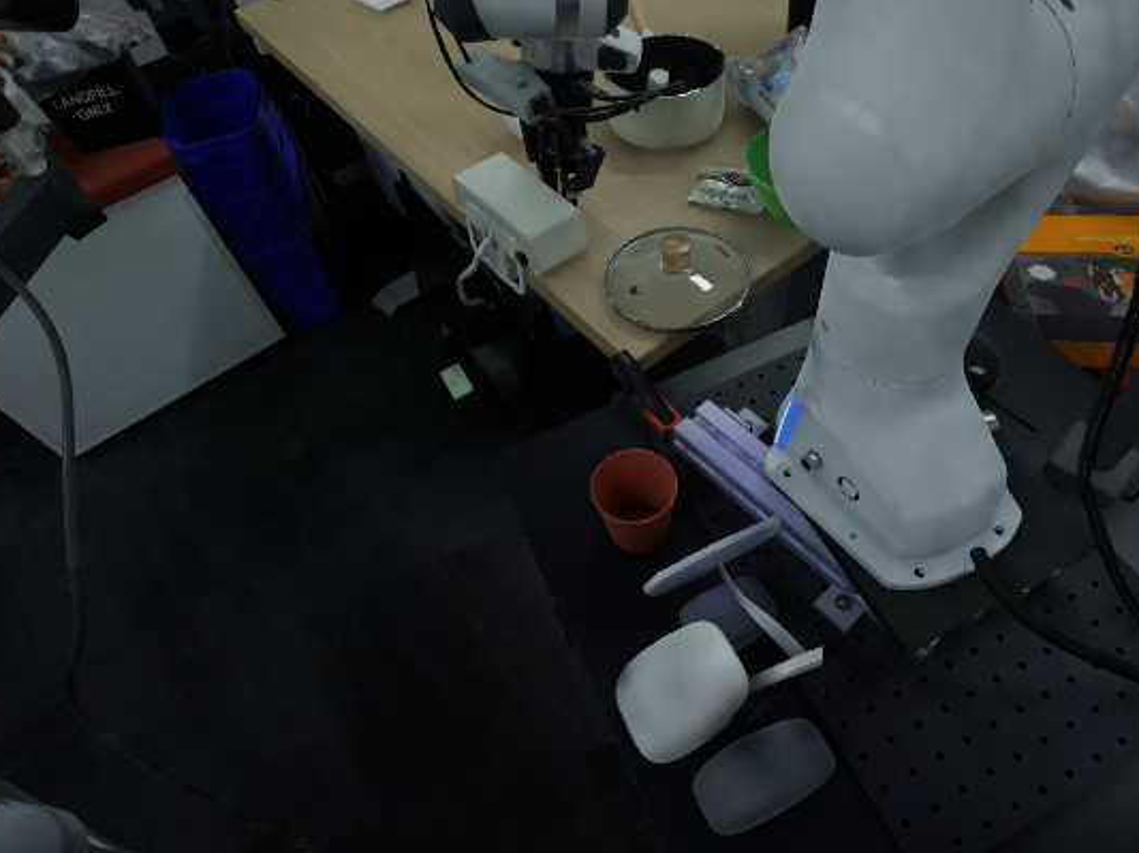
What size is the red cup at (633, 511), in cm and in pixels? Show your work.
Real size ≈ 9.6 cm
Edges: (633, 449), (633, 553)
Size in pixels = 553 - 449 = 104 px
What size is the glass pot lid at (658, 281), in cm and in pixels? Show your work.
Real size ≈ 17.0 cm
Edges: (602, 281), (751, 281)
Size in pixels = 751 - 602 = 149 px
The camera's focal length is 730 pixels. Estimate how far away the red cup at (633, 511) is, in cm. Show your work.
Depth = focal length × real size / size in pixels = 730 × 9.6 / 104 = 67.4 cm
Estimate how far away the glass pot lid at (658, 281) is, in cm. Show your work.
Depth = focal length × real size / size in pixels = 730 × 17.0 / 149 = 83.3 cm
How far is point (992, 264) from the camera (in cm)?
45.0
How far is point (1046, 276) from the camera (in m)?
1.006
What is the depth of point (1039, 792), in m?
0.542
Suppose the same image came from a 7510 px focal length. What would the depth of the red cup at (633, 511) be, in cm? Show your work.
Depth = focal length × real size / size in pixels = 7510 × 9.6 / 104 = 693.2 cm
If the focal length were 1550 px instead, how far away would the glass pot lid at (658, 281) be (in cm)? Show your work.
Depth = focal length × real size / size in pixels = 1550 × 17.0 / 149 = 176.8 cm
